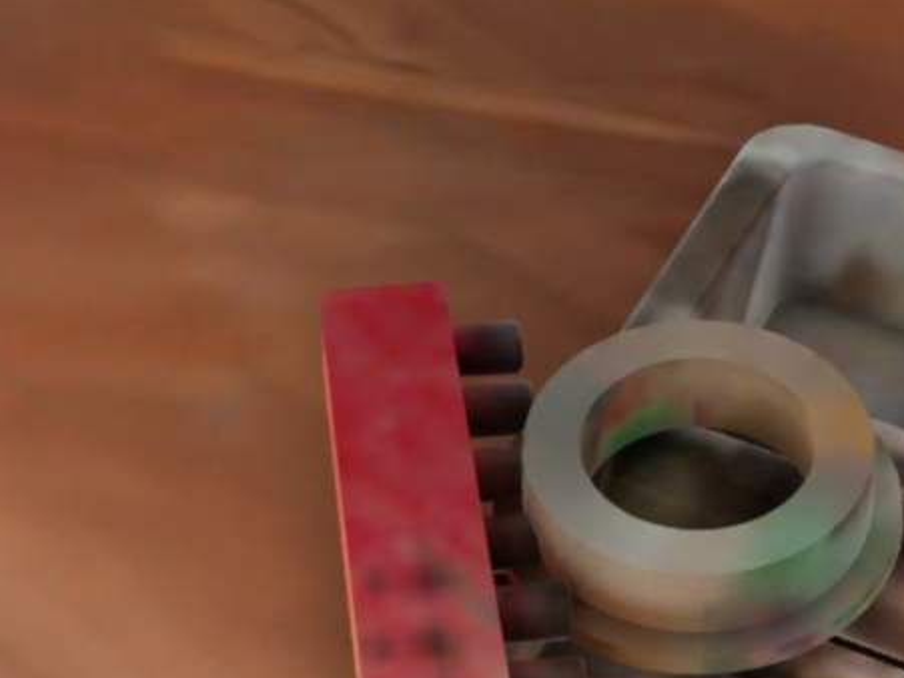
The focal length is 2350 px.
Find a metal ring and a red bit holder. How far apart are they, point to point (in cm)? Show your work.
Metal ring: pixel (800, 604), depth ≈ 22.3 cm
Red bit holder: pixel (423, 606), depth ≈ 21.5 cm
Gap in the image plane ≈ 3.5 cm
Depth gap = 22.3 − 21.5 = 0.8 cm
Distance = √(gap in the image plane² + depth gap²) = √(3.5² + 0.8²) = 3.6 cm
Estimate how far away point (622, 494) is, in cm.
24.4
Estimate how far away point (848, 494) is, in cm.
22.2
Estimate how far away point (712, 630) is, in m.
0.221
